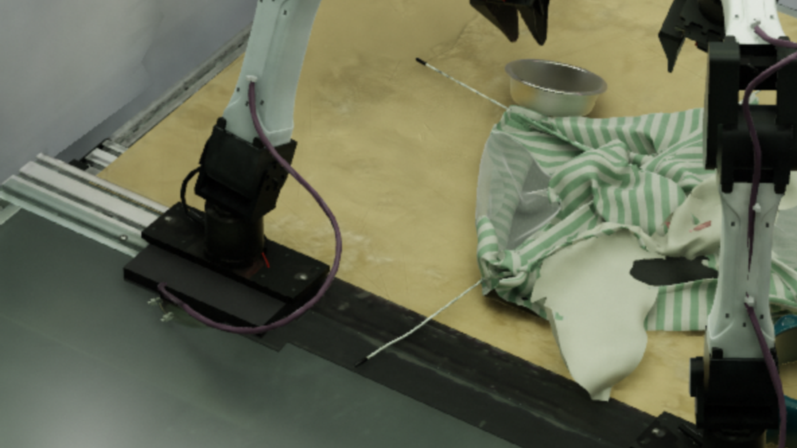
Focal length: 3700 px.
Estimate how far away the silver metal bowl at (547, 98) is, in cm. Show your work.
True span ≈ 10.0 cm
Edges: (510, 80), (597, 97)
Apparent span = sqrt((597 - 510)^2 + (97 - 80)^2) = 89 px
Distance = focal length * true span / apparent span = 3700 * 10.0 / 89 = 415.7 cm
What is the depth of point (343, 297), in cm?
391.3
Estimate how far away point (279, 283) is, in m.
3.888
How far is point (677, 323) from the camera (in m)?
3.884
